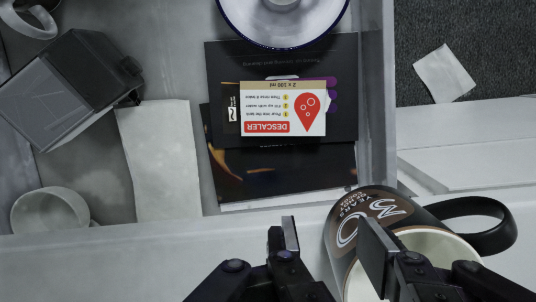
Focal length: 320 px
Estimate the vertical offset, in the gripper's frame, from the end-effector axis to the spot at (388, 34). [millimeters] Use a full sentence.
In the gripper frame, the vertical correction needed to align with the spot at (388, 34) is 131 mm up.
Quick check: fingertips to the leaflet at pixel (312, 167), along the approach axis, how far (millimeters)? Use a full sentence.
In the pointing direction, the distance still to close between the jaws and the leaflet at pixel (312, 167) is 305 mm.
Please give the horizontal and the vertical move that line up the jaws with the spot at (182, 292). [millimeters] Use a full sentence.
The sideways and vertical offset from the gripper's axis to the spot at (182, 292) is 109 mm to the left and 118 mm down.
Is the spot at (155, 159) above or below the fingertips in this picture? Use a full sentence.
The spot at (155, 159) appears above the fingertips in the picture.
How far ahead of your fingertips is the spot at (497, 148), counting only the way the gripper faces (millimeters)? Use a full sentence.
The spot at (497, 148) lies ahead of the gripper tips, along the gripper axis, by 310 mm.
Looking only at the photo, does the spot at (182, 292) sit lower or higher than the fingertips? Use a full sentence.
In the photo, the spot at (182, 292) appears lower than the fingertips.
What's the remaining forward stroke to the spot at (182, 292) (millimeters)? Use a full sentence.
In the gripper's forward direction, the gap from the tips to the spot at (182, 292) measures 119 mm.
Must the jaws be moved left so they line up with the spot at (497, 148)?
No
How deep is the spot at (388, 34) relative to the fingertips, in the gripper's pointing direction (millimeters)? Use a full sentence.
The spot at (388, 34) lies ahead of the gripper tips, along the gripper axis, by 240 mm.
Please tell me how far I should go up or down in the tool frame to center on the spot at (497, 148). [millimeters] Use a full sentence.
For the arm to point straight at the spot at (497, 148), its up/down shift in the gripper's frame is 17 mm down.
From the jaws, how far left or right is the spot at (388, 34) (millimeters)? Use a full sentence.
The arm's lateral step to align the jaws with the spot at (388, 34) is 112 mm to the right.
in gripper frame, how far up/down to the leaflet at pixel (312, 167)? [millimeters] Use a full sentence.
In the gripper's own frame, the vertical correction needed to align with the leaflet at pixel (312, 167) is 45 mm down.
